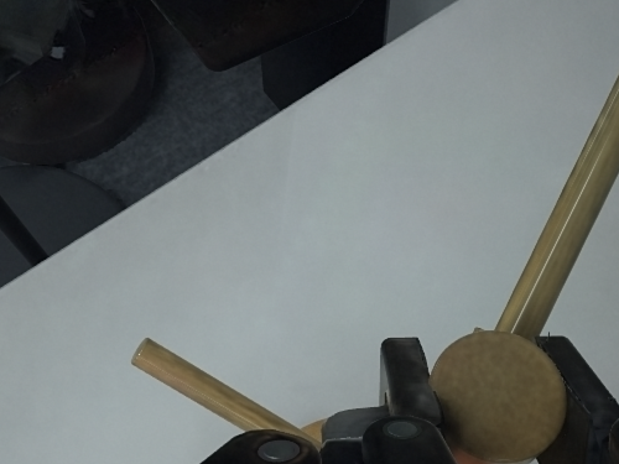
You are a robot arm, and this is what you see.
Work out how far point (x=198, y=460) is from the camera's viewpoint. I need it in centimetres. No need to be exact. 51 centimetres
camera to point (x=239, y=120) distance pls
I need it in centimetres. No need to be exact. 149 centimetres
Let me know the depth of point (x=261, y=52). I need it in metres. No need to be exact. 1.05 metres
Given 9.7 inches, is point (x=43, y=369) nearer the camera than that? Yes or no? no
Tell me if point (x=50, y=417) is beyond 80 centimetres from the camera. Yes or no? no
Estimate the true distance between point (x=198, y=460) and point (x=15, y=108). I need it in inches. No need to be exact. 41 inches
